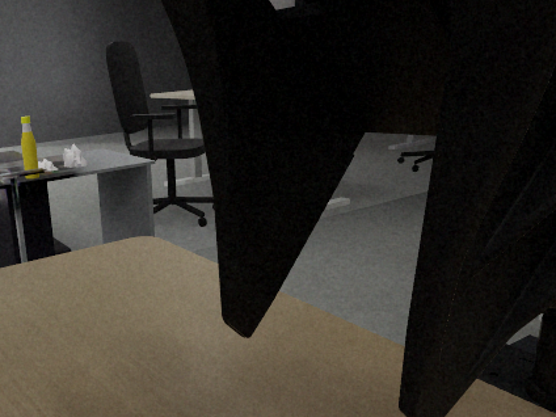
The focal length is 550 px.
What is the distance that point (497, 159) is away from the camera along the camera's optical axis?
4.13 inches

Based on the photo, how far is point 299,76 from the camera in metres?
0.171

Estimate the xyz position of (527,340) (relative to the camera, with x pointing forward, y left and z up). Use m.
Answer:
(0.547, -0.204, -0.118)

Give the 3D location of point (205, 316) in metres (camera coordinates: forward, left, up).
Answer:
(0.552, 0.077, -0.111)

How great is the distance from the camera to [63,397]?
399 millimetres

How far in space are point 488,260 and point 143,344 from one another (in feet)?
1.378

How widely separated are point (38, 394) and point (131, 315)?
15.4 centimetres

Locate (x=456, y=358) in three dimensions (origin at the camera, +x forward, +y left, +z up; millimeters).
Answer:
(126, -34, -32)

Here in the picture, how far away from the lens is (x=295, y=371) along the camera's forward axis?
464 millimetres

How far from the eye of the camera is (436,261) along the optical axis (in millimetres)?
114

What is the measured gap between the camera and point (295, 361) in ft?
1.575

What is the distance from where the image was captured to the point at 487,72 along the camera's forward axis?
0.103m

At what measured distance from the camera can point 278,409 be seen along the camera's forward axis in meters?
0.411

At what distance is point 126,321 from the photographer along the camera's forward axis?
53.1cm

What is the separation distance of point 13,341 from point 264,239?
1.360ft
